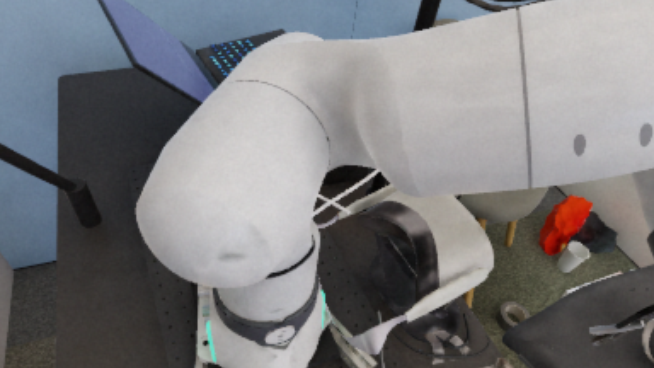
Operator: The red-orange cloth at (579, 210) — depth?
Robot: 172.9cm
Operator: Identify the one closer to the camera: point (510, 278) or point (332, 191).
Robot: point (332, 191)
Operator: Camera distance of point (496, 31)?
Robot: 23.4cm
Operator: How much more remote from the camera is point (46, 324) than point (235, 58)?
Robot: 40.1cm
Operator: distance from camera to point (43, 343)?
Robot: 130.4cm
